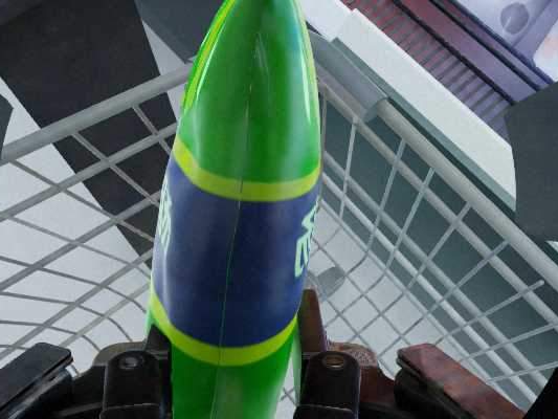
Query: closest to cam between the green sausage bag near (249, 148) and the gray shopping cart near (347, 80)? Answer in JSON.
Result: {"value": "green sausage bag"}
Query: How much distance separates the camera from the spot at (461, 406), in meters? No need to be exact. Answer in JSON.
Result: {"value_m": 0.13}
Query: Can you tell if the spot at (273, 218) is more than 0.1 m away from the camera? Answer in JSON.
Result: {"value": true}
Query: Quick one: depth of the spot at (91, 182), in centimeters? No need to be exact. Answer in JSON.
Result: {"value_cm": 65}
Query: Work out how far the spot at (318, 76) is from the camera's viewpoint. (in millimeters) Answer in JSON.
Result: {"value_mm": 363}
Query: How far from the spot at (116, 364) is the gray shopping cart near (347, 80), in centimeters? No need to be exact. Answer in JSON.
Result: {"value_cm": 24}
